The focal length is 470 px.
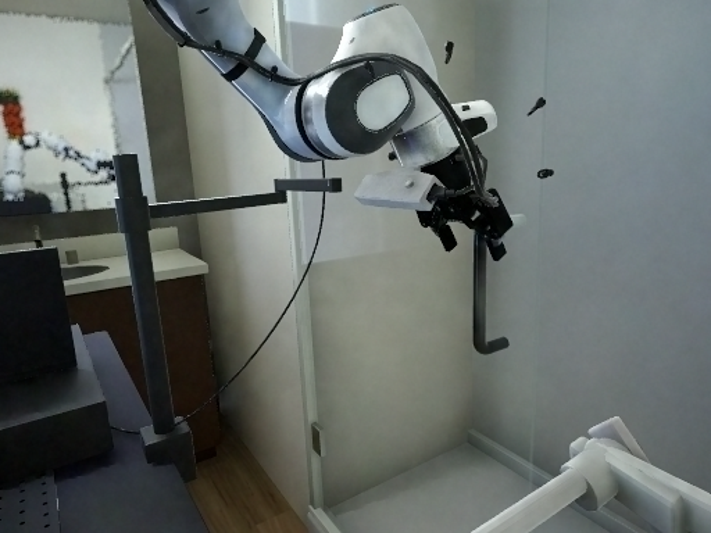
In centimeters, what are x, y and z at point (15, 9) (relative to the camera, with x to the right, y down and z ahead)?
(-122.5, -92.9, 171.2)

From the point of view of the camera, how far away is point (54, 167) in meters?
1.85

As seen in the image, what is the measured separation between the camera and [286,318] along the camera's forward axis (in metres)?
1.46

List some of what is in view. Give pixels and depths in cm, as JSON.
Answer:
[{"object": "white drying rack", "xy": [668, 507], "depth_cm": 20.1}]

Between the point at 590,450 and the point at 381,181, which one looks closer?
the point at 590,450

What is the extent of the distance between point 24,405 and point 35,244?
4.432ft

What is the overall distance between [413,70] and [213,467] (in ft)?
6.33

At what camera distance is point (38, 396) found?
2.547ft

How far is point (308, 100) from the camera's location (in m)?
0.51

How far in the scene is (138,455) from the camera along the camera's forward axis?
75.4cm

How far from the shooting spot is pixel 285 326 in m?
1.48

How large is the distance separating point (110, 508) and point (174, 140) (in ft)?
5.72

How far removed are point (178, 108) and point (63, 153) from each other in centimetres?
49.1

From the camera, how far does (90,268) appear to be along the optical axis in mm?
1840

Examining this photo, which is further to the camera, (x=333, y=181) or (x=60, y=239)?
(x=60, y=239)

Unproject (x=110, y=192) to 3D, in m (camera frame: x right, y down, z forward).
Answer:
(-1.016, -0.308, 1.966)

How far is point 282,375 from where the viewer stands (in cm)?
156.8
